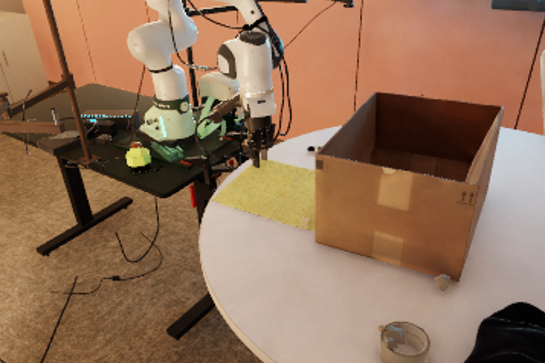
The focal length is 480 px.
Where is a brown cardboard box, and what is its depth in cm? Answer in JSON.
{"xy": [405, 153], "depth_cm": 150.2}
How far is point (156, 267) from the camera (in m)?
2.38
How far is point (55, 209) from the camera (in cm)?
291.5
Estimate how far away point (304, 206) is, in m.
1.43
